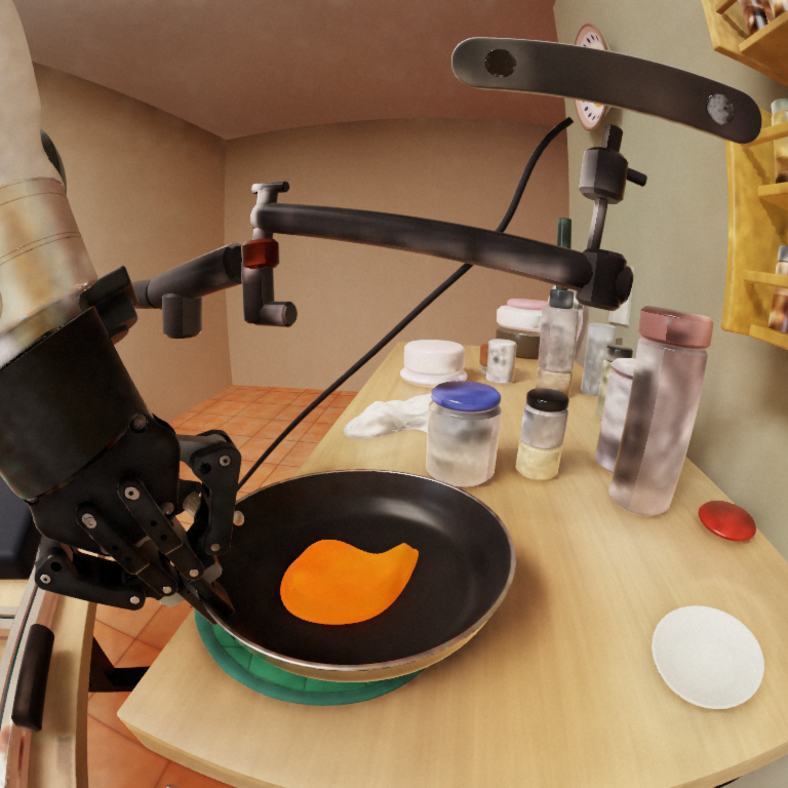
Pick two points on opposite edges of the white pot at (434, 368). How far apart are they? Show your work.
Physical size ≈ 12.0 cm
Opposite edges: (404, 363), (464, 363)
Apparent size = 464 - 404 = 60 px
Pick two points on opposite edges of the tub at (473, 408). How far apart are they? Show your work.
Physical size ≈ 7.6 cm
Opposite edges: (427, 430), (498, 436)
Apparent size = sqrt((498 - 427)^2 + (436 - 430)^2) = 71 px
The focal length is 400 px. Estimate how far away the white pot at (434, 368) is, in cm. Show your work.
Distance = focal length * physical size / apparent size = 400 * 12.0 / 60 = 80.0 cm
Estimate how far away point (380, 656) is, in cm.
18.7
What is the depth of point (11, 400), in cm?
9.1
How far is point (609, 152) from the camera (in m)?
0.168
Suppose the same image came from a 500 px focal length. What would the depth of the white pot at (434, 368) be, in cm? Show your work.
Distance = focal length * physical size / apparent size = 500 * 12.0 / 60 = 100.0 cm
